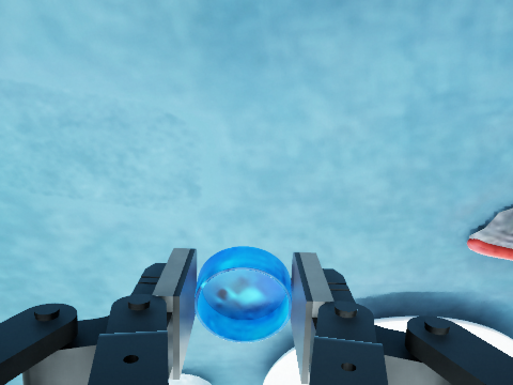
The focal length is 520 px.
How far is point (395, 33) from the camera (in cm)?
21.9
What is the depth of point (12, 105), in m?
0.249
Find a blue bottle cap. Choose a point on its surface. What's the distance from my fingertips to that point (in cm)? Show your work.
Where the fingertips would meet: at (243, 288), depth ≈ 15.4 cm
Blue bottle cap: at (259, 303), depth ≈ 16.9 cm
Ahead = object depth - fingertip depth = 16.9 - 15.4 = 1.5 cm
Right of the fingertips ≈ 0.5 cm
Down from the fingertips ≈ 0.7 cm
Straight-line distance = √(ahead² + right² + down²) = √(1.5² + 0.5² + 0.7²) = 1.7 cm
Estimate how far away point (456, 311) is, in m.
0.353
